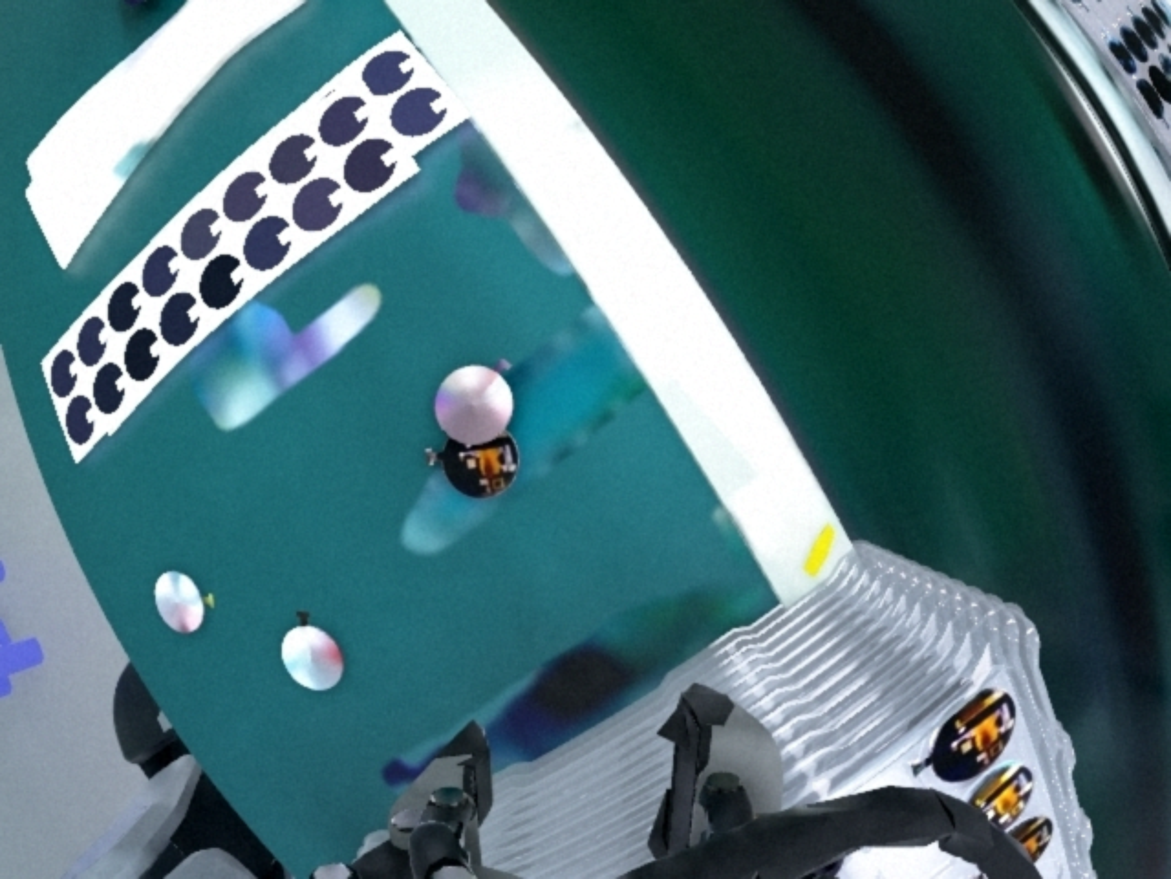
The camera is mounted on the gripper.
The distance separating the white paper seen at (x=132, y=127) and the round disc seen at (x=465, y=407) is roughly 37 cm.
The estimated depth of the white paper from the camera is 32 cm.
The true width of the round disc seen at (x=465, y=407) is 4 cm.
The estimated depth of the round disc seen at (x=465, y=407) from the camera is 33 cm.
